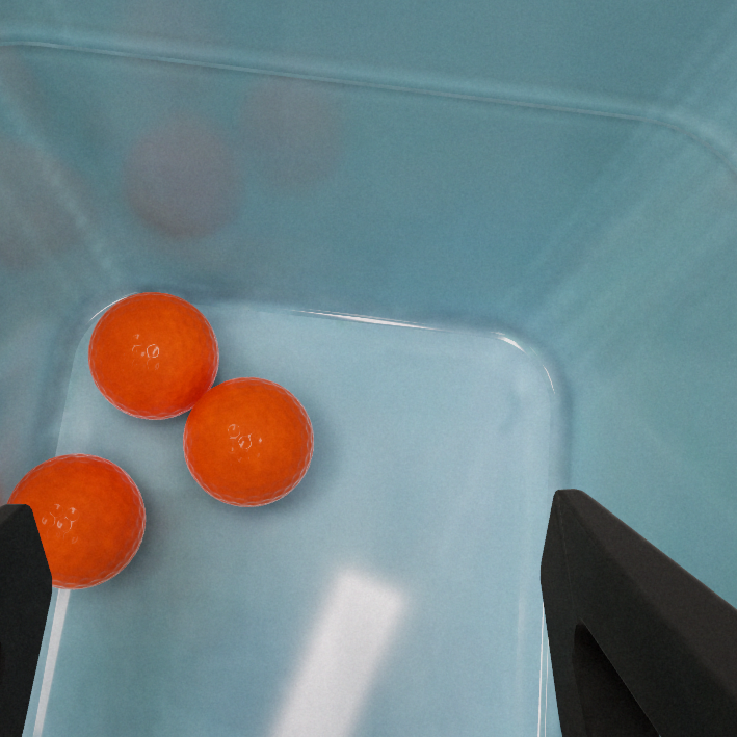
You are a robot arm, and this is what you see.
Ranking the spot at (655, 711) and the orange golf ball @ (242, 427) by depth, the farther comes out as the orange golf ball @ (242, 427).
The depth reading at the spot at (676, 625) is 62 mm.
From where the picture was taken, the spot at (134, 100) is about 206 mm away.
